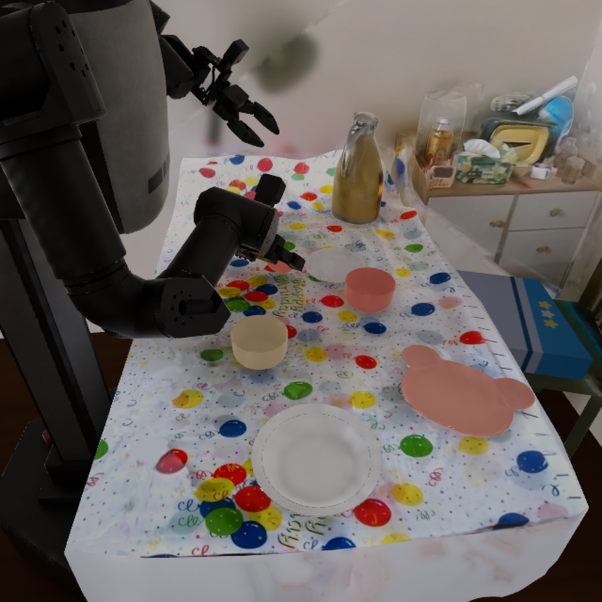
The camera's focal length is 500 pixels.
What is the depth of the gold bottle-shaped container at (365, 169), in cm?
128.4
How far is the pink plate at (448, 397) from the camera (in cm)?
81.9
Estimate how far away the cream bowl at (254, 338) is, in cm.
91.8
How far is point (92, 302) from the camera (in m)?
0.57
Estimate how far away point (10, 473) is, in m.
1.26
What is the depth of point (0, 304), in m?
0.89
